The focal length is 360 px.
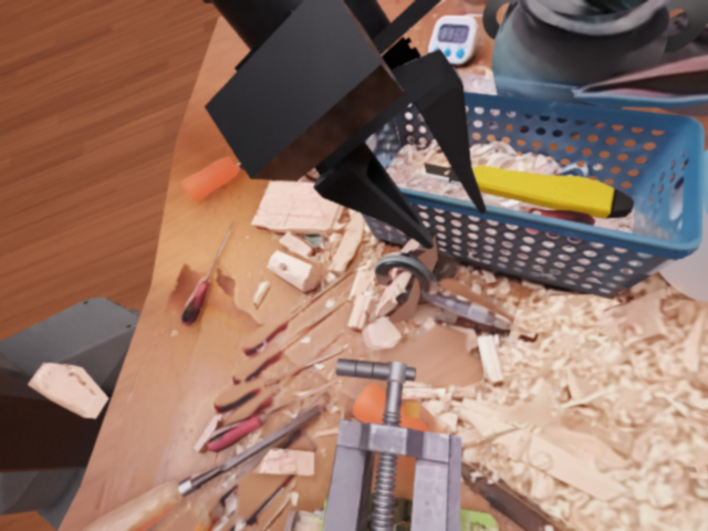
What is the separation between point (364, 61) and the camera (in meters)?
0.077

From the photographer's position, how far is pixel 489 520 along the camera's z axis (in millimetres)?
272

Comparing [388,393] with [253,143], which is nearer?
[253,143]

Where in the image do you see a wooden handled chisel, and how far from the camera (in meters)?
[138, 511], 0.326 meters

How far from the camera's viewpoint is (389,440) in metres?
0.215

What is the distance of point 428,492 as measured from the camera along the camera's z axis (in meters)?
0.215

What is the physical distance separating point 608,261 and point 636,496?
0.177 metres

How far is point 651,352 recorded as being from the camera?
0.299 metres

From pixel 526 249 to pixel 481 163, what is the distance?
0.110 meters

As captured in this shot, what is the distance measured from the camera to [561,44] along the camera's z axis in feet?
1.090

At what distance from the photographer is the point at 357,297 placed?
15.31 inches

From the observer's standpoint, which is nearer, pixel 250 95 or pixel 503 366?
pixel 250 95

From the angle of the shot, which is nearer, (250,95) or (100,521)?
(250,95)

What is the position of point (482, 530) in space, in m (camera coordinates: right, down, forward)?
(0.101, 0.205, 0.270)

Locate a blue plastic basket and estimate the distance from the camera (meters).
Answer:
[704, 172], 0.242 meters

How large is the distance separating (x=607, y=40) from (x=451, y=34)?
0.259 m

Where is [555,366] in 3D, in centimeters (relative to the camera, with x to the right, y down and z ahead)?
(18.6, 9.2, 31.5)

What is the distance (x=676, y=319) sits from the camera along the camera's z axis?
29.7cm

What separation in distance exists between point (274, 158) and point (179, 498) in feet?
1.220

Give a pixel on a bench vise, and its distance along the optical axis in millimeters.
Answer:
(357,464), 232 millimeters
